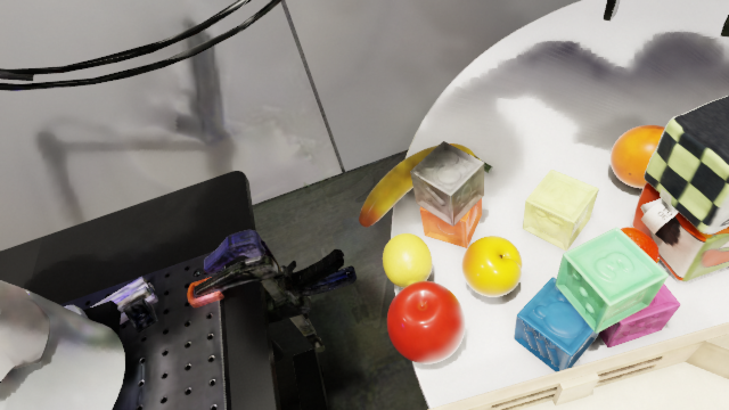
The grey toy block @ (451, 196) is how far from the round red fruit @ (429, 328)? 12.6 cm
Identify whichever of the yellow toy block @ (555, 195) and the blue toy block @ (547, 322) lies farther from the camera. The yellow toy block
Work out how far the spot at (476, 328) is from the camera's viewpoint. 45.8 cm
What distance is the grey toy block @ (451, 196) from the camera at? 43.6 cm
From the camera's point of view, how much farther is the round red fruit @ (429, 328) than the green toy block @ (603, 295)? 5.4 cm
I wonder if the spot at (370, 5) is further away from the camera than the yellow fruit @ (490, 254). Yes
What's the spatial distance between the yellow toy block @ (555, 195) and the spot at (506, 119)? 19.5 cm
i need the depth for the spot at (81, 137) 127.1 cm
